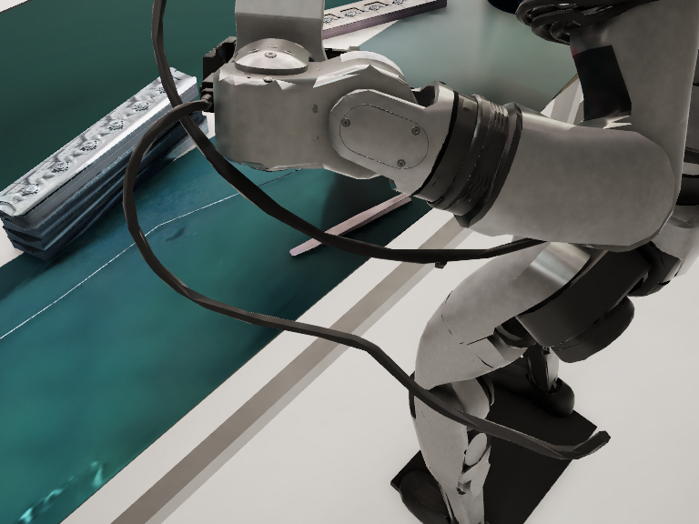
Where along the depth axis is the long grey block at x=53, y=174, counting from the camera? 51.8 cm.
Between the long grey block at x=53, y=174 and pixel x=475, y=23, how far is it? 48.7 cm.
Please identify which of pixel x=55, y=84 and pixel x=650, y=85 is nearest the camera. Pixel x=650, y=85.
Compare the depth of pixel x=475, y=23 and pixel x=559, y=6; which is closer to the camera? Pixel x=559, y=6.
